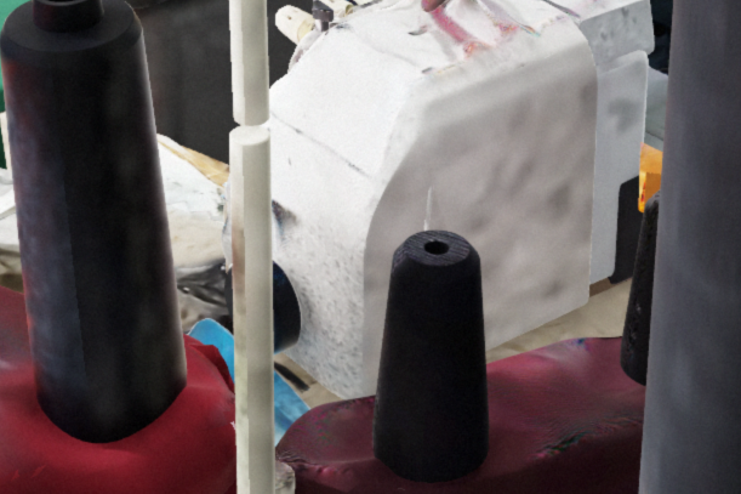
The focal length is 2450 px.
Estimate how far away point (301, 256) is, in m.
1.38
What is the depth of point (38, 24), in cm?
100.8
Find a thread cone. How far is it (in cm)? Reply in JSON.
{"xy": [107, 370], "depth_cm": 106.8}
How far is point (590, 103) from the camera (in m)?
1.41
